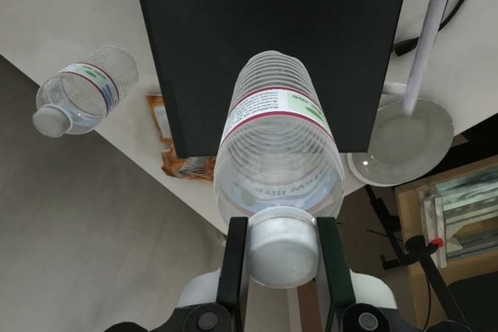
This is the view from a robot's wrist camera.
Query: Does the water bottle near <83, 91> lie closer than 200 mm to the tips of the claw?
Result: No
